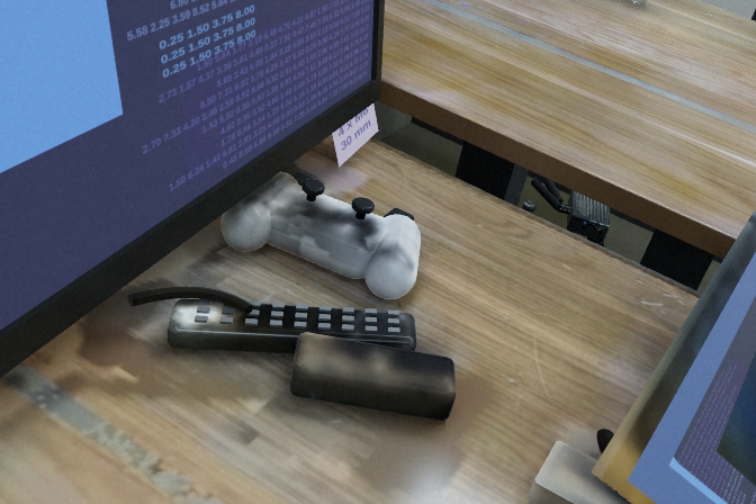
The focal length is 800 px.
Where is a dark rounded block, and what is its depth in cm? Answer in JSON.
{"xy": [313, 360], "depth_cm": 51.4}
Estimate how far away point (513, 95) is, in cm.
85.2
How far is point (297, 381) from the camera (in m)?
0.512
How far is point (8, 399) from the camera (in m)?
0.476
